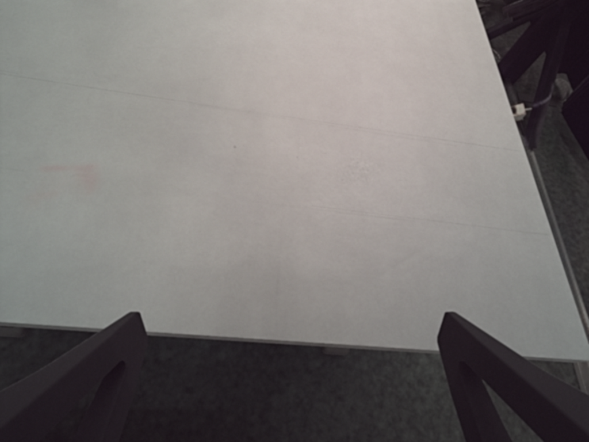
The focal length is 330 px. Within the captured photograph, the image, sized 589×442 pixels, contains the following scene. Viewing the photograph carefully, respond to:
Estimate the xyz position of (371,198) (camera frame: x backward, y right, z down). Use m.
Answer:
(-0.288, 0.067, -0.020)

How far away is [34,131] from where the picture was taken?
26.4 cm

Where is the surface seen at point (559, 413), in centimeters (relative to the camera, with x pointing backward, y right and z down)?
(-6.3, 5.1, 3.7)

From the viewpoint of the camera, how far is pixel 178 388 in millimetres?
716

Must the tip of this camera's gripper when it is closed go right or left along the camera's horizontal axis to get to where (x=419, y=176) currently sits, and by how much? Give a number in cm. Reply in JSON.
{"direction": "right", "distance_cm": 11.6}

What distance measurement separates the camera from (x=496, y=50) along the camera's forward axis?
1.47 m

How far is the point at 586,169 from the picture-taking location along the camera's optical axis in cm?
122.7

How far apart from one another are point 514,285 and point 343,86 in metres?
0.24

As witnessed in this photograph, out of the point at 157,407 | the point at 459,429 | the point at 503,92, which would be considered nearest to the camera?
the point at 503,92

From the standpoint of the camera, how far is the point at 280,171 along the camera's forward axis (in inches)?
11.22

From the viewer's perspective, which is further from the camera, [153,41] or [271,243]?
[153,41]

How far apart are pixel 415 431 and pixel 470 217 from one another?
67.3 cm

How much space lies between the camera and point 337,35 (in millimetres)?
379

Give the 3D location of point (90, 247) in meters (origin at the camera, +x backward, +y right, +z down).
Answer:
(-0.232, -0.142, 0.018)

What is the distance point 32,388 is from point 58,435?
80.4 cm

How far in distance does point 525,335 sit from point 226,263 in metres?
0.23

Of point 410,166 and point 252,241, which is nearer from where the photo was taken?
point 252,241

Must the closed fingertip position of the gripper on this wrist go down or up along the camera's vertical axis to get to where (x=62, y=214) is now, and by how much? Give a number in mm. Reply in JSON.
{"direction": "up", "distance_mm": 39}

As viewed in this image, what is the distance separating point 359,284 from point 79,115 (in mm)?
266

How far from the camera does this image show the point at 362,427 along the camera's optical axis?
74.0 cm

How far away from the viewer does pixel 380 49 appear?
1.250 feet

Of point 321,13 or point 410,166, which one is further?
point 321,13

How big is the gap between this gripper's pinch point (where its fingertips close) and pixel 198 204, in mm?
172

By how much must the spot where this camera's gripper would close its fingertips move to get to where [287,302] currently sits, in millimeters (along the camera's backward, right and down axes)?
(-125, -4, 23)

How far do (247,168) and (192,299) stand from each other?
11.5cm

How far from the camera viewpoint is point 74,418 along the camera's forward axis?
0.67 meters

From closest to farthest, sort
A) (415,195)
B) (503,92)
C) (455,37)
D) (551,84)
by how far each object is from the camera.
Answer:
(415,195) → (503,92) → (455,37) → (551,84)
